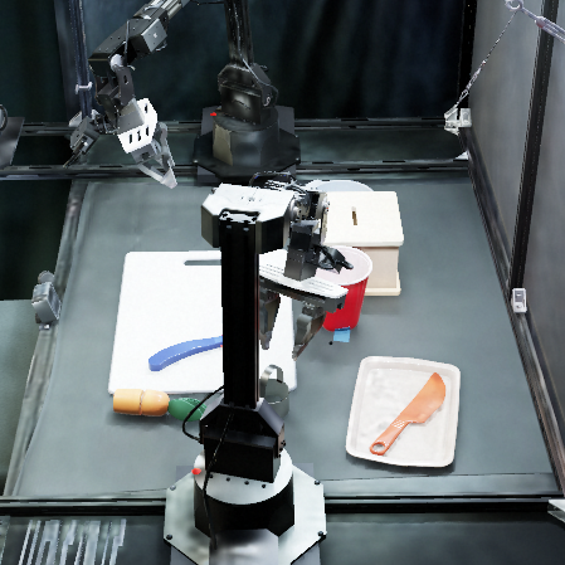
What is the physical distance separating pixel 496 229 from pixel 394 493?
0.667m

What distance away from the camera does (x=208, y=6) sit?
238.2 cm

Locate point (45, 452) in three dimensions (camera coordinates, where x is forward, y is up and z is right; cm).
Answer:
(173.7, -23.7, -33.1)

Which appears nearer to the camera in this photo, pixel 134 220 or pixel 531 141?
pixel 531 141

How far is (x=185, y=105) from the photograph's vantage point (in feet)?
8.139

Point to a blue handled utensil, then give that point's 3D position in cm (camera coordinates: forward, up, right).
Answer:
[167, 355], at (187.4, -11.0, -17.3)

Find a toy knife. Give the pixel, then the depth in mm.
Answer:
(413, 410), 1792 mm

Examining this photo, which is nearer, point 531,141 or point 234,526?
point 234,526

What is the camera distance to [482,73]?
2306mm

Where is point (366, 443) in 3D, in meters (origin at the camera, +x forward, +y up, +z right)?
(1.746, -0.226, 0.118)

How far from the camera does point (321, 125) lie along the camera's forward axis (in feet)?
8.103

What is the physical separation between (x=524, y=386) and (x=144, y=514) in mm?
598

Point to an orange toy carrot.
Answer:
(151,404)

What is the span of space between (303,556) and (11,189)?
1.345m

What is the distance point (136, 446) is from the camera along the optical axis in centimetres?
174.7

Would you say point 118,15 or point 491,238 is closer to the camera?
point 491,238

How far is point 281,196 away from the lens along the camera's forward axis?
1401 millimetres

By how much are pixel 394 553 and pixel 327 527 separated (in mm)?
94

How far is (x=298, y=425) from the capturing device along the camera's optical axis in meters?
1.779

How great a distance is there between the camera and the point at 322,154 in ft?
7.894

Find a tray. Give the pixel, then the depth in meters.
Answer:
(383, 390), 1.836 meters
